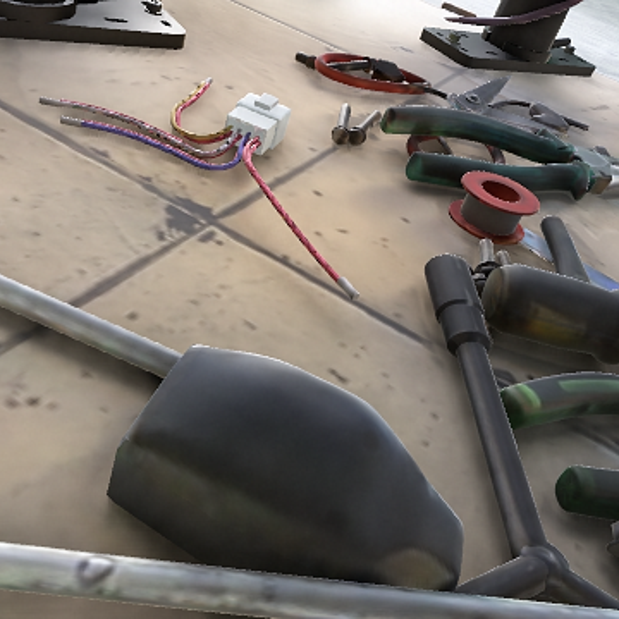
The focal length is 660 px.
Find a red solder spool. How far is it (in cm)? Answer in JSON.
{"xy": [489, 202], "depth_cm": 32.1}
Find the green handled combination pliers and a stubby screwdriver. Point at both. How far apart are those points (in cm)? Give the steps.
Green handled combination pliers: pixel (604, 169), depth ≈ 41.8 cm
Stubby screwdriver: pixel (556, 308), depth ≈ 25.2 cm
Difference in the image plane ≈ 13.3 cm
Depth difference = 41.8 - 25.2 = 16.6 cm
Straight-line distance = √(difference in the image plane² + depth difference²) = √(13.3² + 16.6²) = 21.3 cm
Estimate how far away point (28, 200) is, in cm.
25.6
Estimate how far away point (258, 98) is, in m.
0.342
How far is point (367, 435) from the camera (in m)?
0.157
